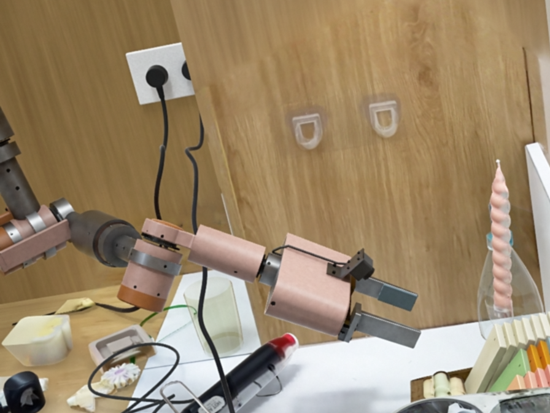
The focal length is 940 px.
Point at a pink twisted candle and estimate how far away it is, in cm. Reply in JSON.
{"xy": [498, 216], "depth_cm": 108.6}
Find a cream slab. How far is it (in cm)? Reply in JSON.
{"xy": [487, 365], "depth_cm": 105.1}
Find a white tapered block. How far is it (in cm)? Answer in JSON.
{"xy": [40, 337], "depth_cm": 143.0}
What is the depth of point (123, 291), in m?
1.028
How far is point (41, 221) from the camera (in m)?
1.273
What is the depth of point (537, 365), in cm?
98.8
